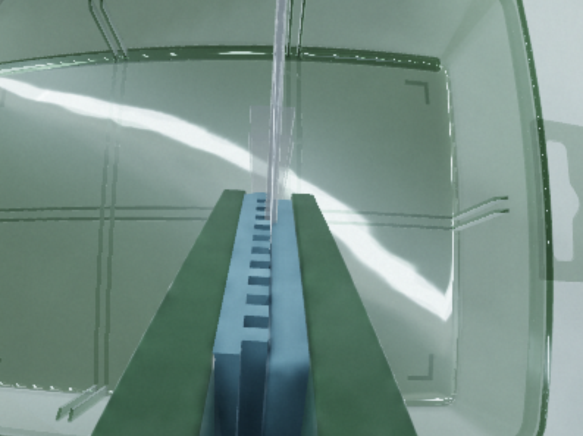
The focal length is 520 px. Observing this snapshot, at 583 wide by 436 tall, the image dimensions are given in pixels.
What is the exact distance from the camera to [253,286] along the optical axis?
47 millimetres

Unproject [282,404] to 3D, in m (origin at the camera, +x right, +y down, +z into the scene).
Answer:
(-0.001, 0.014, 0.038)

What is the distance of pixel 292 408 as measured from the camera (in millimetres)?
38

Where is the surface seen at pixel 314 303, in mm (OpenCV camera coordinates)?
(2, 7, 45)

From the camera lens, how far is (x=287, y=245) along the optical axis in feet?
0.197

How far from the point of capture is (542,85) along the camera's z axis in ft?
0.543

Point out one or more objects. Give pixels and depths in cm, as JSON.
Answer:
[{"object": "clear plastic panel", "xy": [270, 178], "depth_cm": 6.9}]

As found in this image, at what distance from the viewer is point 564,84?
0.166 metres

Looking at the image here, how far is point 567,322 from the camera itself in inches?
5.94

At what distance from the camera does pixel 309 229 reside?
64 mm

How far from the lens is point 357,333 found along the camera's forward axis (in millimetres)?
40
